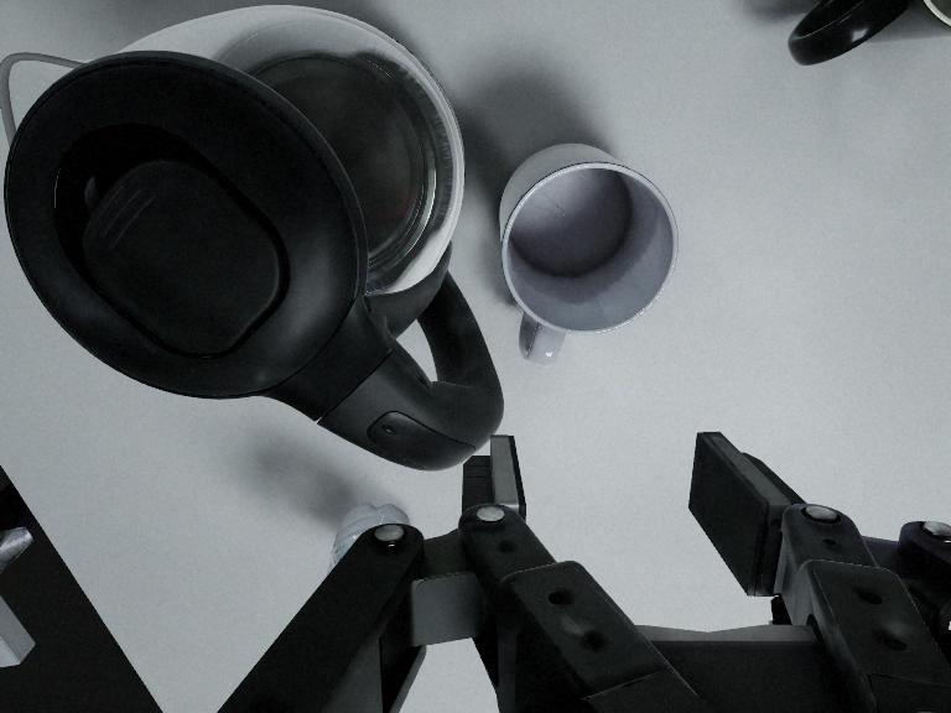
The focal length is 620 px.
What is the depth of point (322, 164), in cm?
18.7
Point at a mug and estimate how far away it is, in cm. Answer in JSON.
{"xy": [568, 235], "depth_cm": 40.2}
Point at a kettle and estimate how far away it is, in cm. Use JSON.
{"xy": [155, 176], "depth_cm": 17.9}
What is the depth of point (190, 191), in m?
0.18
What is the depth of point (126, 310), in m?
0.20
